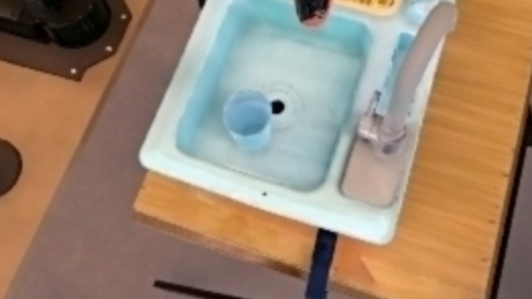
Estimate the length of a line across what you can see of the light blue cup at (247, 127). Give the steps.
Actual span: about 6.5 cm
Edge pixels: (247, 90), (247, 150)
Span in the image = 150 - 90 = 60 px
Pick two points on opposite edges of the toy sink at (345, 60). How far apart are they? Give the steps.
Actual span: about 26.2 cm
Edge pixels: (199, 17), (430, 86)
Span in the image = sqrt((430 - 199)^2 + (86 - 17)^2) = 241 px
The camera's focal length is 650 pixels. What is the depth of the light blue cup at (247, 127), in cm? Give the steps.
Distance from the camera = focal length * actual span / span in the image = 650 * 6.5 / 60 = 70.4 cm
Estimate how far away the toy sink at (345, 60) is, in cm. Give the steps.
Distance from the camera = focal length * actual span / span in the image = 650 * 26.2 / 241 = 70.7 cm
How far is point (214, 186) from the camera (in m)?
0.648
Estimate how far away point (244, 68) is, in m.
0.767
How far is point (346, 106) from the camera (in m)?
0.733
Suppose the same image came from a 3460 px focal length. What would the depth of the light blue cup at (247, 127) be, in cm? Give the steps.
Distance from the camera = focal length * actual span / span in the image = 3460 * 6.5 / 60 = 374.8 cm
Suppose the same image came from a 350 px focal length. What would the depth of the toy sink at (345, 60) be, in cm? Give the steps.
Distance from the camera = focal length * actual span / span in the image = 350 * 26.2 / 241 = 38.0 cm
